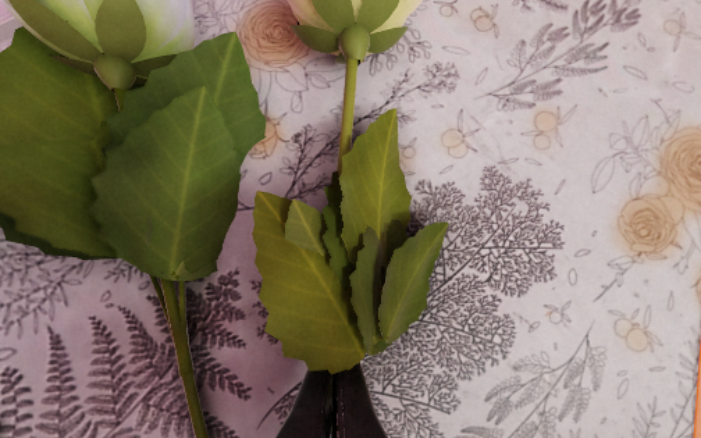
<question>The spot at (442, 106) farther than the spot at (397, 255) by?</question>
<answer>38 millimetres.</answer>
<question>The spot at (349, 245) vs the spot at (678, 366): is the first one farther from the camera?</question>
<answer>No.</answer>
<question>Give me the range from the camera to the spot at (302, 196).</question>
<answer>123 millimetres.</answer>
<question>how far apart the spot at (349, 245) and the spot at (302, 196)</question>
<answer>47 millimetres.</answer>
